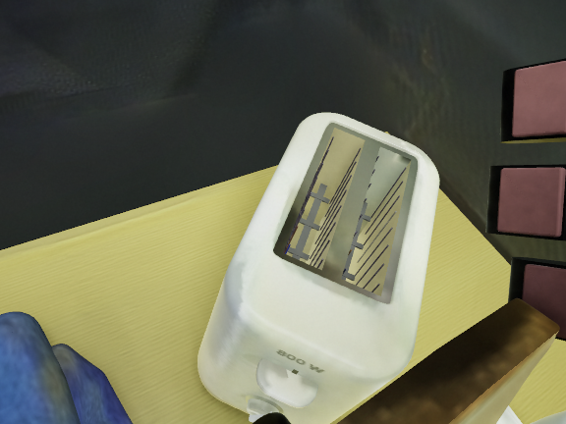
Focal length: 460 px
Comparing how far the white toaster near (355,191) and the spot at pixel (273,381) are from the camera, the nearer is the spot at pixel (273,381).
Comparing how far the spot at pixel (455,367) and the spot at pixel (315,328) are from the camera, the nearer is the spot at pixel (455,367).
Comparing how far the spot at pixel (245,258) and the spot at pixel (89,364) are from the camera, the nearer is the spot at pixel (245,258).
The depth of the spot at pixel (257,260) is 30.1 cm.
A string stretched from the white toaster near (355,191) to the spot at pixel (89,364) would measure 25.3 cm.
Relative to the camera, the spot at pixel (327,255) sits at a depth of 32.1 cm.
